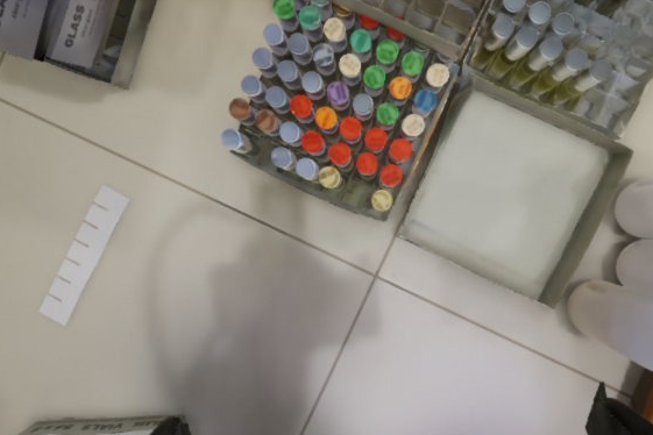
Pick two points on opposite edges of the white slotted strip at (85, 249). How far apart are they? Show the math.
Physical size ~ 13.8 cm
Endpoints: (51, 318), (115, 191)
Size in pixels = sqrt((115 - 51)**2 + (318 - 191)**2) = 142 px
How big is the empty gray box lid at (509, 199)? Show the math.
Physical size ~ 15.7 cm
Endpoints: (475, 274), (551, 109)
Size in pixels = sqrt((551 - 475)**2 + (274 - 109)**2) = 182 px
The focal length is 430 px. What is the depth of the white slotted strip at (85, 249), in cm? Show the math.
Depth = focal length * physical size / size in pixels = 430 * 13.8 / 142 = 41.8 cm
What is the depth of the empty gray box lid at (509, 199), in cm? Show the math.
Depth = focal length * physical size / size in pixels = 430 * 15.7 / 182 = 37.1 cm
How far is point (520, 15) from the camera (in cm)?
37.1
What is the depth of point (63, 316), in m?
0.411
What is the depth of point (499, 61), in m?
0.353
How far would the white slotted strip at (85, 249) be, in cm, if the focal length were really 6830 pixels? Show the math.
Depth = focal length * physical size / size in pixels = 6830 * 13.8 / 142 = 663.8 cm
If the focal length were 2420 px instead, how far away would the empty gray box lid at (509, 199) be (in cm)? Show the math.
Depth = focal length * physical size / size in pixels = 2420 * 15.7 / 182 = 208.8 cm
